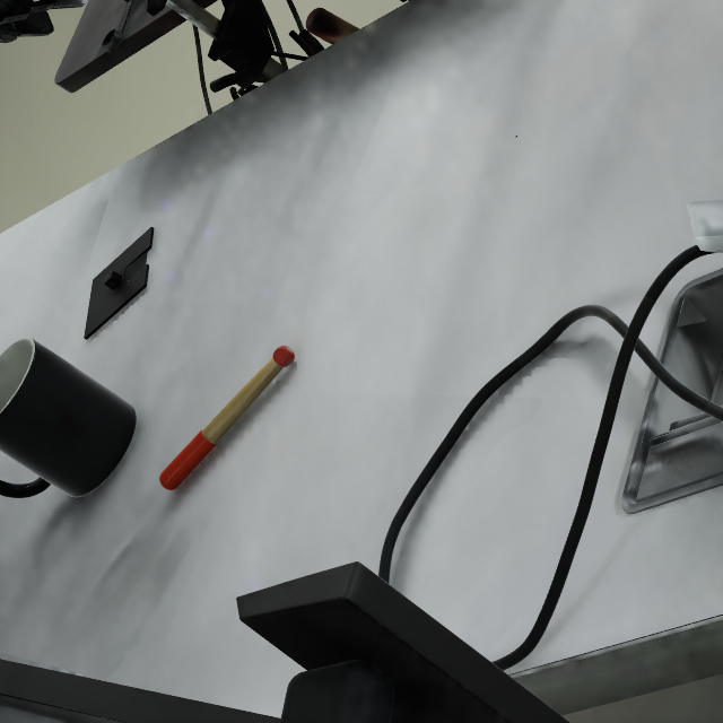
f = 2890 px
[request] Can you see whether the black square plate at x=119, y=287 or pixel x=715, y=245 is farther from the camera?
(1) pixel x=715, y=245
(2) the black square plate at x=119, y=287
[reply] (2)
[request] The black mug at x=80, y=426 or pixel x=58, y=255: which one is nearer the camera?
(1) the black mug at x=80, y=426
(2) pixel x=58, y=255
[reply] (1)
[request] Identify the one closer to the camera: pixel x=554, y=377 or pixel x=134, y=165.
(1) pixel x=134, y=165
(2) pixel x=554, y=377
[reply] (2)
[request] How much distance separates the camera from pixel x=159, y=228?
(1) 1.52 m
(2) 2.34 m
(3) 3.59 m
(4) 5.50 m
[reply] (2)
